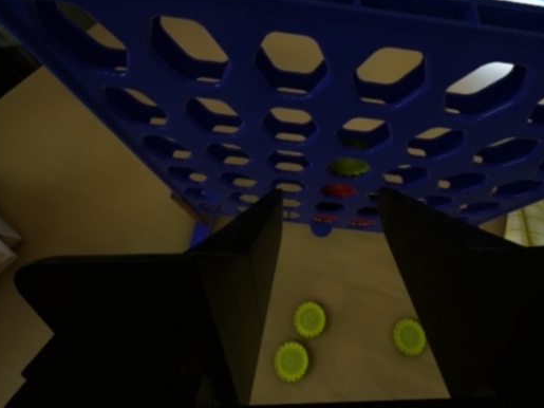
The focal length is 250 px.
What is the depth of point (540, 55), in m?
0.074
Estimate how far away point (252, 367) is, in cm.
7.1
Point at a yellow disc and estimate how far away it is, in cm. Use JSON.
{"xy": [287, 355], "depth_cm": 23.9}
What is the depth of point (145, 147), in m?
0.142
